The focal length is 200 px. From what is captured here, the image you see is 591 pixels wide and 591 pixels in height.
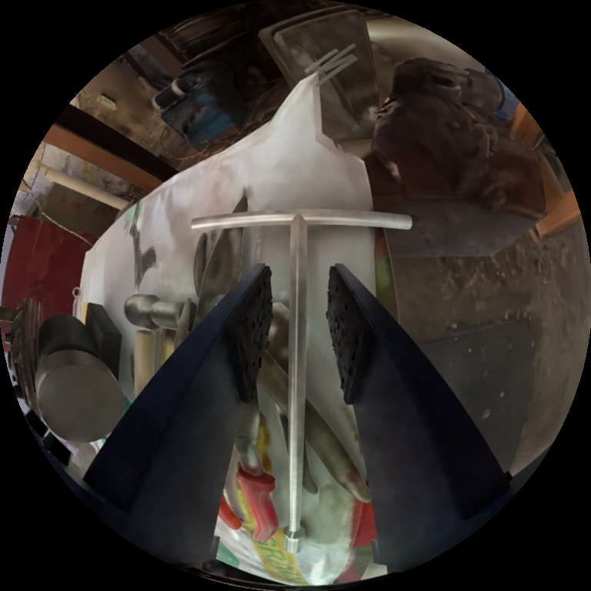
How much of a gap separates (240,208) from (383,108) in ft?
0.654

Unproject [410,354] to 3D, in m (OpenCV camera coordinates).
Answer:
(0.019, 0.010, 0.029)

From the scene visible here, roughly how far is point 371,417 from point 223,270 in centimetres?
11.5

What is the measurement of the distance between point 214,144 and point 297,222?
408 millimetres

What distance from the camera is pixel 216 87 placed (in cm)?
21.2

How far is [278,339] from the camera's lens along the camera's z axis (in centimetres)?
11.4

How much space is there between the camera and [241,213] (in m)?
0.098

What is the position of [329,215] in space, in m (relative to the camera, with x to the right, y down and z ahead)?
(0.017, -0.040, 0.095)

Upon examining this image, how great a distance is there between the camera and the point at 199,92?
196 mm

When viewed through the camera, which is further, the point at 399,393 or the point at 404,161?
the point at 404,161

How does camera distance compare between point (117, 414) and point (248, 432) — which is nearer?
point (248, 432)

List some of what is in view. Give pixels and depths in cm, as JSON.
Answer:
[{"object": "hammer", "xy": [148, 306], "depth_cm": 13.5}, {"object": "red handled pliers", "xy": [256, 495], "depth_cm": 8.4}, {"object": "blue electric motor", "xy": [199, 105], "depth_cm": 22.2}, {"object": "grey engine block", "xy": [90, 382], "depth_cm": 11.4}]

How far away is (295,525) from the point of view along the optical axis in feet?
0.256

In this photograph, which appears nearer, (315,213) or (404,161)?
(315,213)

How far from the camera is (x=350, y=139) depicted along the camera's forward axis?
222 millimetres

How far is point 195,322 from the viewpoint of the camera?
12.4cm

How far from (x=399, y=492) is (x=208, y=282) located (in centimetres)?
13.4

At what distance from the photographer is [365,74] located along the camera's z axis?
11.3cm
